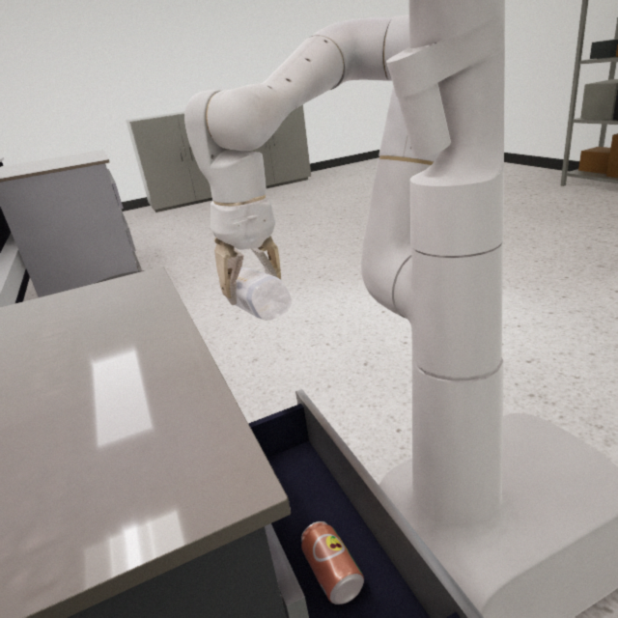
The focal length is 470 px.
* **range the soda can @ (323, 544) to the plastic bottle @ (264, 291):** 0.441 m.
* **width of the soda can:** 0.066 m.
* **estimated depth of the plastic bottle:** 0.689 m.
